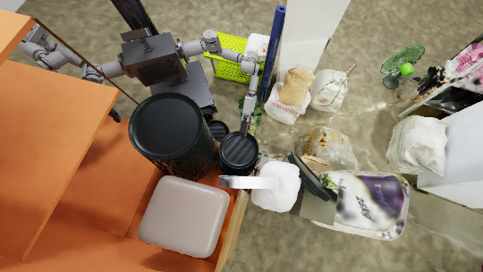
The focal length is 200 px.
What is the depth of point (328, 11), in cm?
126.2
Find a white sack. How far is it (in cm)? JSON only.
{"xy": [275, 110], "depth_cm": 206.7}
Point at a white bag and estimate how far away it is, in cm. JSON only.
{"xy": [328, 74], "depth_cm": 194.3}
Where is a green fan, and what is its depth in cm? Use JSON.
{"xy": [389, 63], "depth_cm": 226.5}
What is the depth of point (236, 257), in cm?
183.0
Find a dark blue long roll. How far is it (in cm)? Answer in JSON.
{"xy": [270, 51], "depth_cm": 171.1}
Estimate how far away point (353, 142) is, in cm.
221.8
